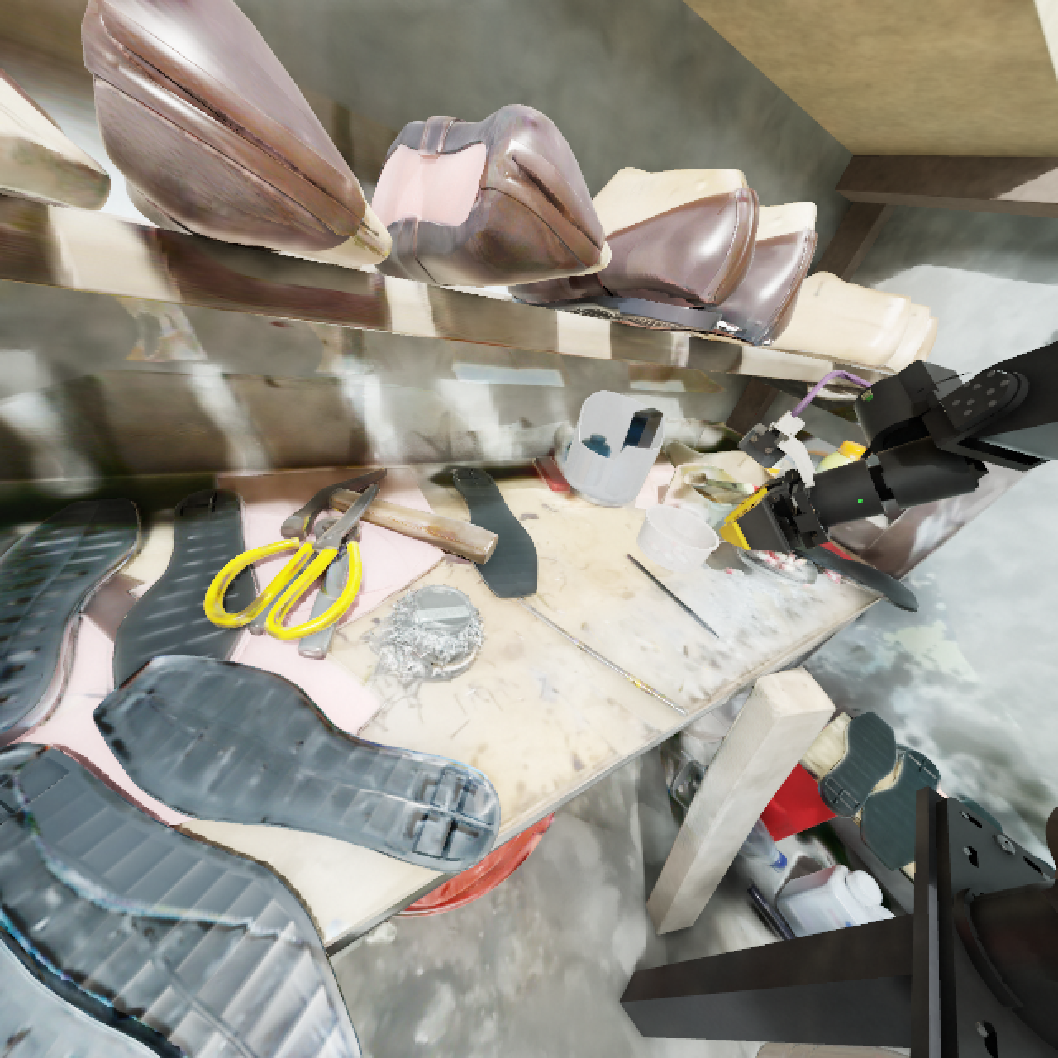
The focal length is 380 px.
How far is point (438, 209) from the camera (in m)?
0.166
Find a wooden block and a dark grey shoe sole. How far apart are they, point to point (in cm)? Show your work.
Wooden block: at (767, 728), depth ≈ 37.8 cm
Dark grey shoe sole: at (514, 554), depth ≈ 43.0 cm
Offset in the image plane ≈ 30.5 cm
Depth offset = 43.0 - 37.8 = 5.2 cm
Distance = sqrt(offset in the image plane^2 + depth offset^2) = sqrt(30.5^2 + 5.2^2) = 30.9 cm
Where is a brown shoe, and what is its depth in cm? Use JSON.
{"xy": [442, 176], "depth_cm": 16.9}
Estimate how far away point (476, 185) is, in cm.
14.2
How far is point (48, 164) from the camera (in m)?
0.133
